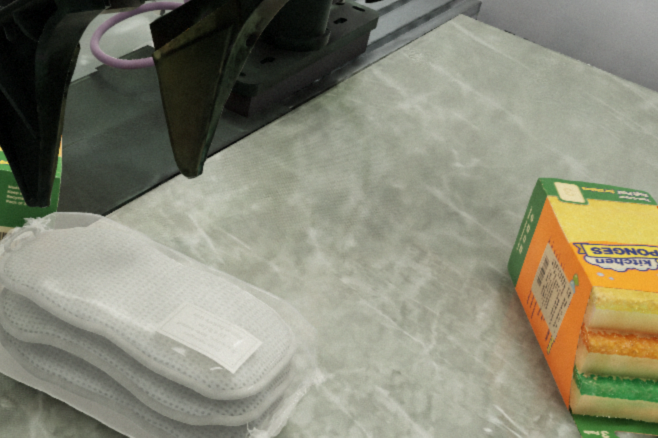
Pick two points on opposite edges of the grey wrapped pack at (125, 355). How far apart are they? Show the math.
True size ≈ 9.4 cm
Edge pixels: (97, 419), (174, 250)
Apparent size = √((174 - 97)² + (419 - 250)²) = 186 px
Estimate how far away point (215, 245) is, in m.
0.851
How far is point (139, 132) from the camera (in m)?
0.954
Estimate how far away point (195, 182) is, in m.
0.911
